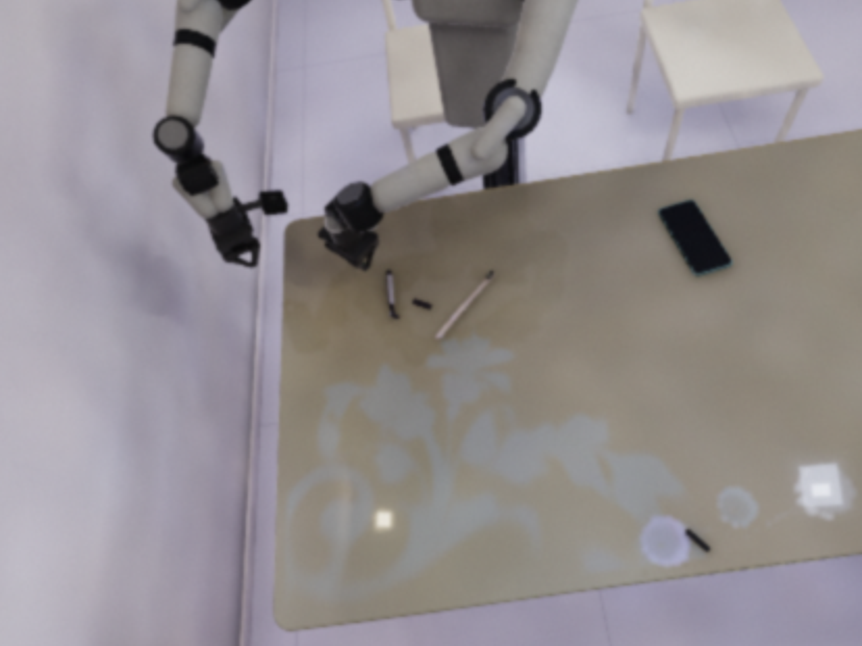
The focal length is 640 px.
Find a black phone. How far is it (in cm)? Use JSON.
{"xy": [700, 238], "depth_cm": 123.6}
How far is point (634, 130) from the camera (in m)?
2.374
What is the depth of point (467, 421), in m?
1.120
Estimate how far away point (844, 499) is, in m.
0.991
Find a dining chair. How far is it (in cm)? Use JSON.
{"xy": [746, 57], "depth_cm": 185.5}
